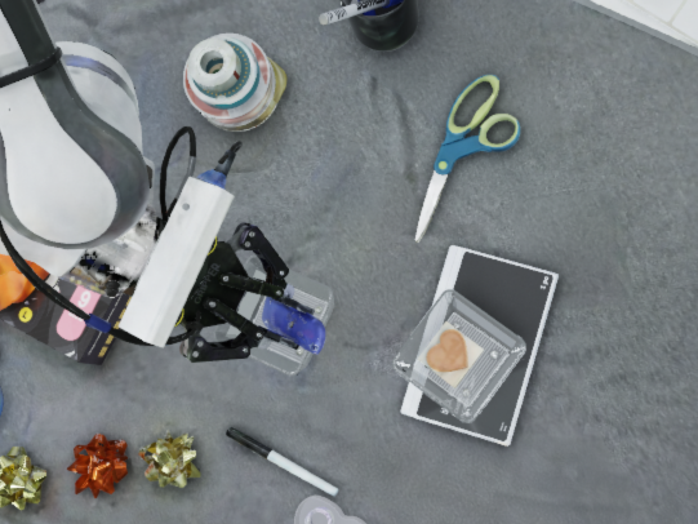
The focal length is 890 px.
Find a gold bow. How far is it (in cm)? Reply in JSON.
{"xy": [16, 469], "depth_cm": 101.2}
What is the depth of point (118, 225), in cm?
60.3
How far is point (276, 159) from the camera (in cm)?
103.1
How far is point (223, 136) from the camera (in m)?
1.04
